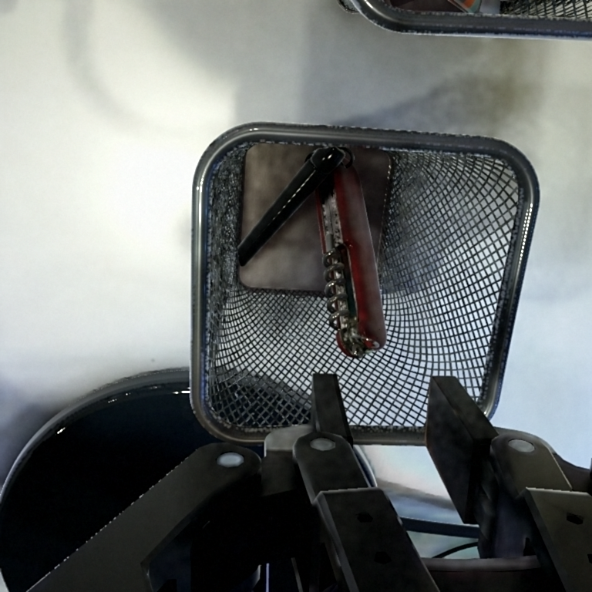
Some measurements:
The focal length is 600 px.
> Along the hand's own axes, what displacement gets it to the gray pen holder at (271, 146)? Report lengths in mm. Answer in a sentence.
The gripper should go 31 mm left, 69 mm up and 118 mm forward.
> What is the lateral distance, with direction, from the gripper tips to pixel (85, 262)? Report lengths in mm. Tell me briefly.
117 mm left, roughly.
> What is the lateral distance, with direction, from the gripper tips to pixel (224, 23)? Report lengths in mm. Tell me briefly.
50 mm left, roughly.
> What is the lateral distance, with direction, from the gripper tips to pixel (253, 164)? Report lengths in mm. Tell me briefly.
39 mm left, roughly.
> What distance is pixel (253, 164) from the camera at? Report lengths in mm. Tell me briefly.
Looks like 266 mm.
